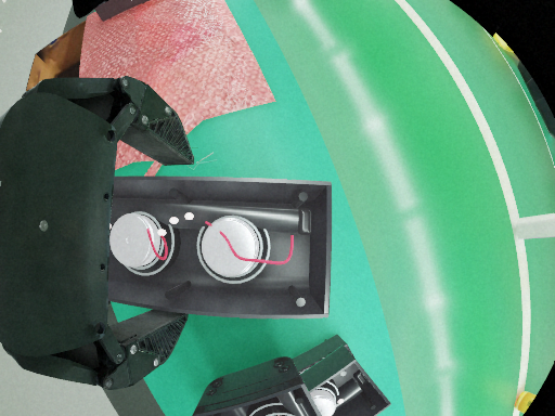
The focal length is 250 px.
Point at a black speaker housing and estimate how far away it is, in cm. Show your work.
Location: (160, 248)
Edges: (218, 316), (222, 176)
Size in the image = √((222 − 218)² + (316 − 176)²) = 140 px
Real size ≈ 9.3 cm
Distance = focal length × real size / size in the image = 250 × 9.3 / 140 = 16.6 cm
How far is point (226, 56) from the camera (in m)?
0.369
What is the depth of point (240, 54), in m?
0.371
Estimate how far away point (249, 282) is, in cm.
20.6
